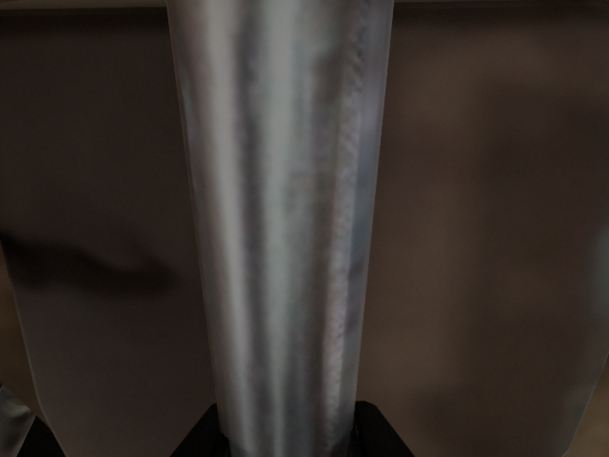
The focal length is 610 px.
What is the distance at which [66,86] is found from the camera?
107 millimetres

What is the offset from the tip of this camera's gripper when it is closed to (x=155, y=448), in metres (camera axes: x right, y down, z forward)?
(-0.033, 0.019, 0.047)

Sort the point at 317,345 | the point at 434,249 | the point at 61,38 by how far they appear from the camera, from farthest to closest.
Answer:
the point at 434,249 > the point at 61,38 > the point at 317,345

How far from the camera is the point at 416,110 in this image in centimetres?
11.2

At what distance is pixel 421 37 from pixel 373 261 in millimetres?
45

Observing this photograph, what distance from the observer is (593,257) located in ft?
0.417

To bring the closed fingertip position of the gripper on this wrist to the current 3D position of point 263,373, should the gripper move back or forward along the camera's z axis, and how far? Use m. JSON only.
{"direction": "back", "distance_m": 0.026}

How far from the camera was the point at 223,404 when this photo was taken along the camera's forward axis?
8.0cm

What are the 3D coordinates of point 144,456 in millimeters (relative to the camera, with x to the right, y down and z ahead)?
(-38, 55, 146)

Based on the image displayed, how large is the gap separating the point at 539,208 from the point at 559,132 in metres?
0.016

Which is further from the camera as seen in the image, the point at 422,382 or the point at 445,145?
the point at 422,382

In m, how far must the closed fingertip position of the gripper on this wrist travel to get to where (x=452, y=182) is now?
0.057

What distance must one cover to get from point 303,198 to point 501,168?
2.72 inches

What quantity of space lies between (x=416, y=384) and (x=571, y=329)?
0.036m

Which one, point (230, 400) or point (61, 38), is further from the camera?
point (61, 38)

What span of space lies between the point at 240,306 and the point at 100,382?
0.267 ft

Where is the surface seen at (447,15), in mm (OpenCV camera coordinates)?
(25, -37, 105)

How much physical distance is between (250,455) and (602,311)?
9.1 cm

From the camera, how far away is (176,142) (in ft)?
0.369

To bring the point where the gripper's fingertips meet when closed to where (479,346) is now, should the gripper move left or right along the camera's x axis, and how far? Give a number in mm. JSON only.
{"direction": "right", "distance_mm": 42}

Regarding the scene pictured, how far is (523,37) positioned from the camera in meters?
0.107

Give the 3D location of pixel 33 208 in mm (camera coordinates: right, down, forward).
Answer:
(-52, -4, 117)

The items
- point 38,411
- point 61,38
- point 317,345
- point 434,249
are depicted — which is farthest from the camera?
point 38,411

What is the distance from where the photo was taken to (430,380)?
0.458ft

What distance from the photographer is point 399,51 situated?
10.7 centimetres

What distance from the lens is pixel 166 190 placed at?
0.382 feet

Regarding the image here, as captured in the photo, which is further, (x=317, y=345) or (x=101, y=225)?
(x=101, y=225)
